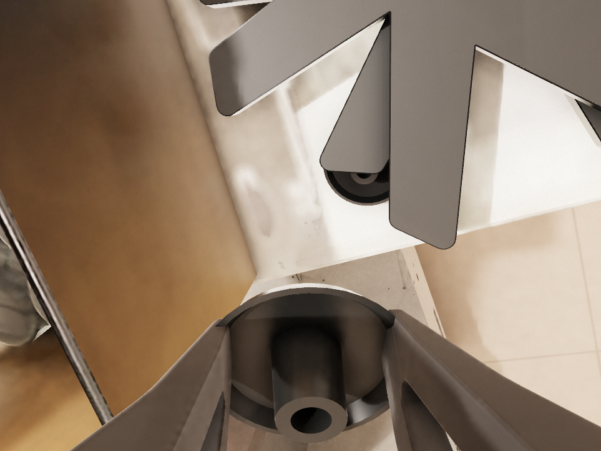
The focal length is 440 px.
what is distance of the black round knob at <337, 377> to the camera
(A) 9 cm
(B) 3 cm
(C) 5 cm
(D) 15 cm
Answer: A
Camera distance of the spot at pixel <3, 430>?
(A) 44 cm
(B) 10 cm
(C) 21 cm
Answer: C
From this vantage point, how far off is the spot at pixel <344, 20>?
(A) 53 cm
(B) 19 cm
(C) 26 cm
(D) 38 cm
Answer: B
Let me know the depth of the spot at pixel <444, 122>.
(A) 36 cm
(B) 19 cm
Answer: B
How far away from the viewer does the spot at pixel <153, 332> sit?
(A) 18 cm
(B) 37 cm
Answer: A
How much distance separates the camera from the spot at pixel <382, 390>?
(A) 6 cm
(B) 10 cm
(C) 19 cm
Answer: B
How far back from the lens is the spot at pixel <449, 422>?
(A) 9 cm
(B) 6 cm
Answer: B
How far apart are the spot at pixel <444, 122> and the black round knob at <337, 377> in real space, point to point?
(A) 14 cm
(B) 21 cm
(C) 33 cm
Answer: A
